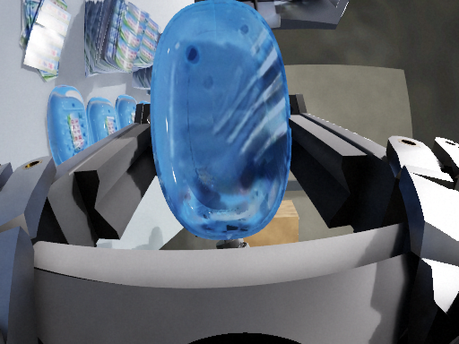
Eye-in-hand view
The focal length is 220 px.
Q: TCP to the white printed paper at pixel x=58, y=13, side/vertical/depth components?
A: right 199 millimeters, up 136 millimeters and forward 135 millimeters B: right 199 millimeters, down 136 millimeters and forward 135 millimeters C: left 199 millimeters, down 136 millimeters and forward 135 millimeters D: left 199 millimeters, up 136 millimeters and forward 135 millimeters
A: D
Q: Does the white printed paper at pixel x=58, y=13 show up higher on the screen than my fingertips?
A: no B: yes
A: B
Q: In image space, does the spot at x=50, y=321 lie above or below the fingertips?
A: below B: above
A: A
